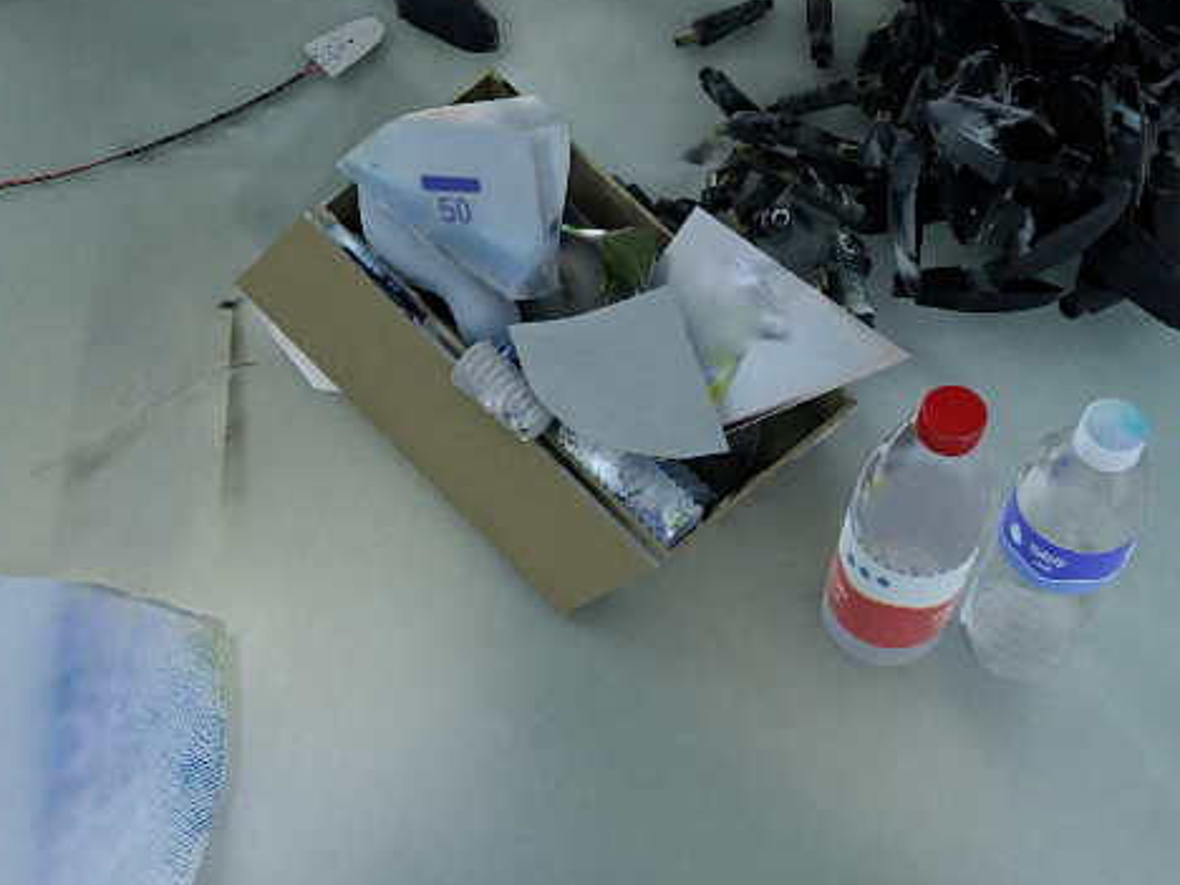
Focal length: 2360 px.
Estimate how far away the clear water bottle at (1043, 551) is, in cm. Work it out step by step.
Actual size ≈ 6.0 cm
Edge pixels: (996, 532), (1113, 581)
Size in pixels = sqrt((1113 - 996)^2 + (581 - 532)^2) = 127 px
Depth = focal length * actual size / size in pixels = 2360 * 6.0 / 127 = 111.5 cm
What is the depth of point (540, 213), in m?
1.320
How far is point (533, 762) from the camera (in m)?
1.272
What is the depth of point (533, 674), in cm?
129.7
